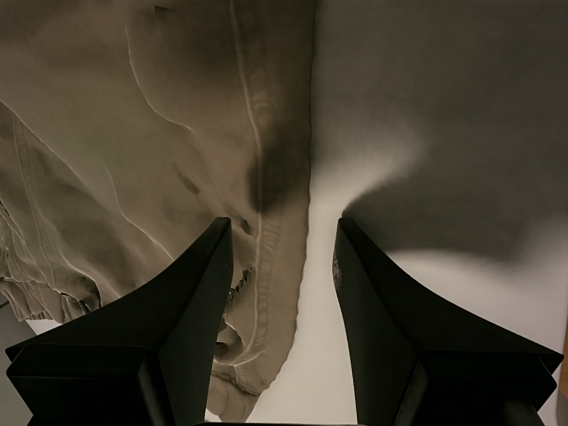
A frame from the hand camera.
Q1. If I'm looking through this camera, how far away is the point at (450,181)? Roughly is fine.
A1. approximately 10 centimeters

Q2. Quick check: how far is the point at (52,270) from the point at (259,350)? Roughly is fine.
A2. approximately 15 centimeters

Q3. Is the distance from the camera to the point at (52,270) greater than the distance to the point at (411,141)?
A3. yep

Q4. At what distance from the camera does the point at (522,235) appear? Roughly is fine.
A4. approximately 10 centimeters

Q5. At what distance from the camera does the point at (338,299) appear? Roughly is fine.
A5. approximately 12 centimeters

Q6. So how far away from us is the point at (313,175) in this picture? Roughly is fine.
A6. approximately 12 centimeters

